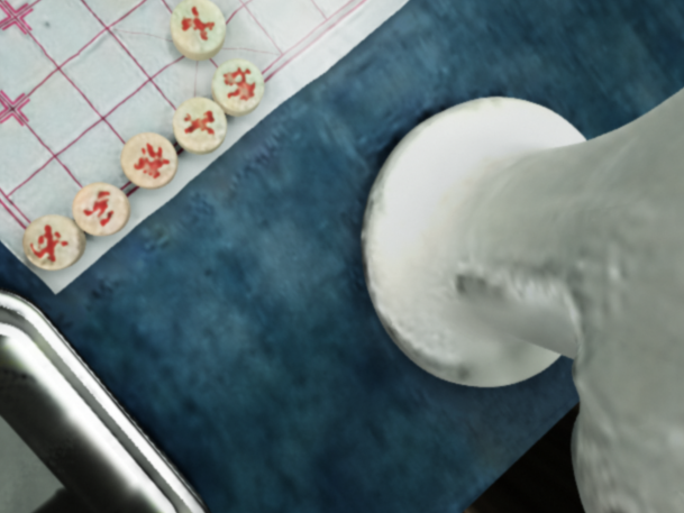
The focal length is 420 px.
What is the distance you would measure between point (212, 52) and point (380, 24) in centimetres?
8.7

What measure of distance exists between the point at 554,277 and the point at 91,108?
0.195 metres

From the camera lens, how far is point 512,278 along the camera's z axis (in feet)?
0.544

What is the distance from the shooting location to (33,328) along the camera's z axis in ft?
0.525

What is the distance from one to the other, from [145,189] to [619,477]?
192mm

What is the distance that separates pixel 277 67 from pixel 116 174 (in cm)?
9.4

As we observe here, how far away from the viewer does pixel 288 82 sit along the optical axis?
0.665 feet

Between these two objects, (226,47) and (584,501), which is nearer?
(584,501)

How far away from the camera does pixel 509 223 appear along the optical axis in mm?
166

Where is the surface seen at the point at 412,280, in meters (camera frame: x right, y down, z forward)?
(0.031, 0.011, 0.213)

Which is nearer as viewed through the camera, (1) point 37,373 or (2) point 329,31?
(1) point 37,373

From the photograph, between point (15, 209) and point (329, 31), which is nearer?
point (15, 209)

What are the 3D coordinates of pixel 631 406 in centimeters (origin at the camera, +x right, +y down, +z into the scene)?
(6.5, 3.5, 11.5)

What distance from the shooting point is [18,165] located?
0.536 ft

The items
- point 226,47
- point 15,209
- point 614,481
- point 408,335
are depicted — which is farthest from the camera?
point 408,335

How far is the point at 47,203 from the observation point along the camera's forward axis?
6.65 inches

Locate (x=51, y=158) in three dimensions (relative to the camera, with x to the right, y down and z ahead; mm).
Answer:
(-134, -45, 168)

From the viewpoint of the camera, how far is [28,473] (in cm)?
17.0

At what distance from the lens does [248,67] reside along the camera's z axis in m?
0.186

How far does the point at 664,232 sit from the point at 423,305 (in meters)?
0.118

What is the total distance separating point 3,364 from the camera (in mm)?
163

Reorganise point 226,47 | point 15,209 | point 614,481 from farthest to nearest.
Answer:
point 226,47 > point 15,209 > point 614,481

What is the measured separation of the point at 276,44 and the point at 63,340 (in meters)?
0.170
